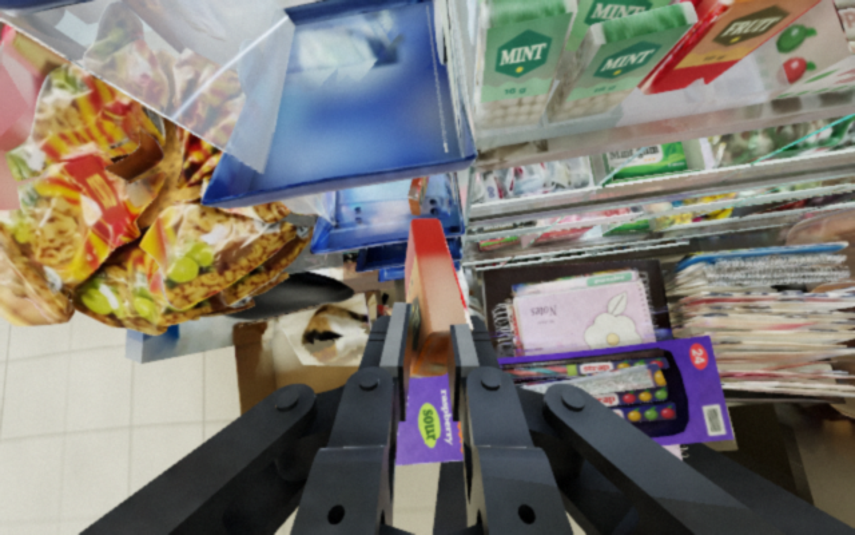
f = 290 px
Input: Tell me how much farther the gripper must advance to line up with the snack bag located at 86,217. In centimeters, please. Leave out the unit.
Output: 22.0
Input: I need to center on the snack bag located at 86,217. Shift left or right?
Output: left
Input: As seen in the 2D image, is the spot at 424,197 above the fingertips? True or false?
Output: True
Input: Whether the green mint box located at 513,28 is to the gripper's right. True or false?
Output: True
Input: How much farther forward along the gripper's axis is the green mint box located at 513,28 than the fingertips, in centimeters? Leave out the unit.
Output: 5.5
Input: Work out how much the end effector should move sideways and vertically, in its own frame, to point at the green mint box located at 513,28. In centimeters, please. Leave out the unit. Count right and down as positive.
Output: 3.5, -11.0
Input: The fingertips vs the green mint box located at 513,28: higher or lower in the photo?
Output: Lower
